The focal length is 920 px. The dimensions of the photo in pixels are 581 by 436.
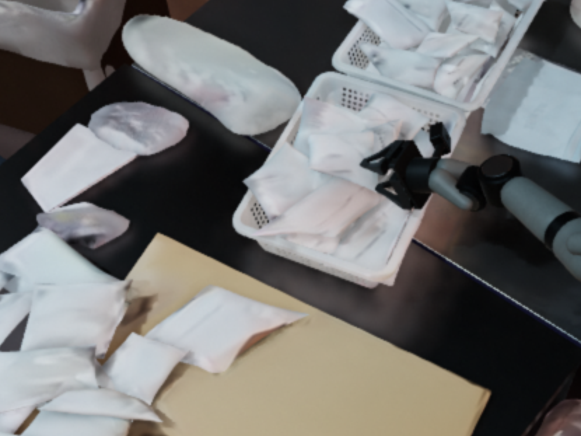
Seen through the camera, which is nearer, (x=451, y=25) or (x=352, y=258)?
(x=352, y=258)

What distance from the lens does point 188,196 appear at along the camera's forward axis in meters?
1.803

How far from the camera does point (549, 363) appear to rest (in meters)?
1.543

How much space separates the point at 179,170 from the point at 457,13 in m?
0.631

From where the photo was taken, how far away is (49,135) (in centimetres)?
192.8

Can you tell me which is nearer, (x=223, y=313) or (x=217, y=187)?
(x=223, y=313)

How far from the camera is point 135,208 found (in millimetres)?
1797

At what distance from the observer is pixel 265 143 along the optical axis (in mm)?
1866

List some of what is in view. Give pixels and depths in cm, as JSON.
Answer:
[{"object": "white envelope", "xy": [357, 146], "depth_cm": 165.5}]

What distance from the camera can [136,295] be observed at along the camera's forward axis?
5.494ft

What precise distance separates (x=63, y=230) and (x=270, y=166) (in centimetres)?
43.7

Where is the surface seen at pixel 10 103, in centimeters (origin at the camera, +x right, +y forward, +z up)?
(-88.4, 285.3, 36.3)

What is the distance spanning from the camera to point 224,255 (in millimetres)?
1716

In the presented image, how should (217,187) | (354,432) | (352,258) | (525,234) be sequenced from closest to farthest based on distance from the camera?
(354,432), (352,258), (525,234), (217,187)

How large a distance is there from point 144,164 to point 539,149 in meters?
0.775

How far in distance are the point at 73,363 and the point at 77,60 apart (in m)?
1.204

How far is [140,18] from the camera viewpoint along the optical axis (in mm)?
2043

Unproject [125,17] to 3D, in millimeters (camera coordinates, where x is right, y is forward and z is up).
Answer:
(-489, 2697, 592)
